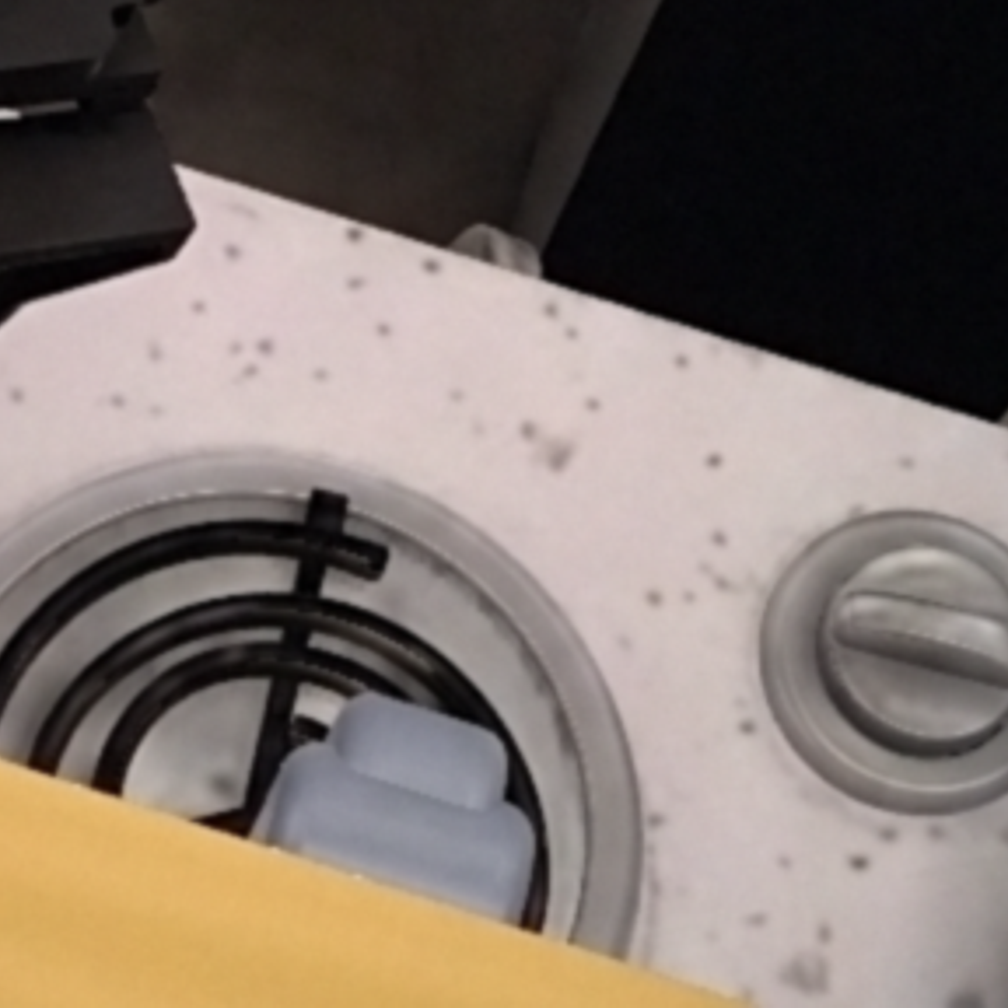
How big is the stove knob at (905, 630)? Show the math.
Physical span: about 3.5 cm
Opposite edges: (849, 574), (998, 723)
Apparent span = sqrt((998 - 849)^2 + (723 - 574)^2) = 211 px
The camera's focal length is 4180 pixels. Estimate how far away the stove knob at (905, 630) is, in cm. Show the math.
Distance from the camera = focal length * physical span / apparent span = 4180 * 3.5 / 211 = 69.3 cm
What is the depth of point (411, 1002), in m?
0.242
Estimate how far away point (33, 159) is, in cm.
55.4
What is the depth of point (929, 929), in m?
0.707
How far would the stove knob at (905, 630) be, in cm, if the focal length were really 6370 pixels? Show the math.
Distance from the camera = focal length * physical span / apparent span = 6370 * 3.5 / 211 = 105.7 cm
